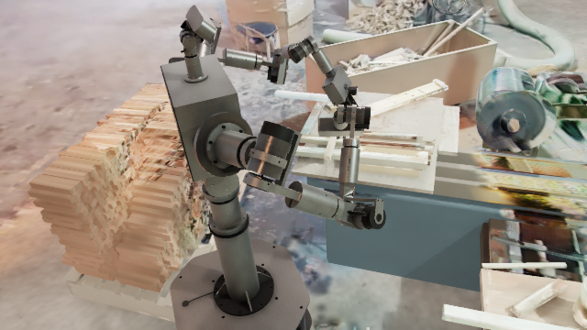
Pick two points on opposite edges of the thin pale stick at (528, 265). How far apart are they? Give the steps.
Actual span ≈ 29.3 cm
Edge pixels: (481, 266), (566, 265)
Span in pixels = √((566 - 481)² + (266 - 265)²) = 85 px
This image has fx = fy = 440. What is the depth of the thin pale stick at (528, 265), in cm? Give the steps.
Distance from the camera = focal length · actual span / span in pixels = 440 · 29.3 / 85 = 151.7 cm
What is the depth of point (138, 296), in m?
2.089
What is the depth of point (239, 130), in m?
1.143
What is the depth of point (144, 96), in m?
2.401
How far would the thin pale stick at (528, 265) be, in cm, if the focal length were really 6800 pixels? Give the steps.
Distance from the camera = focal length · actual span / span in pixels = 6800 · 29.3 / 85 = 2344.0 cm
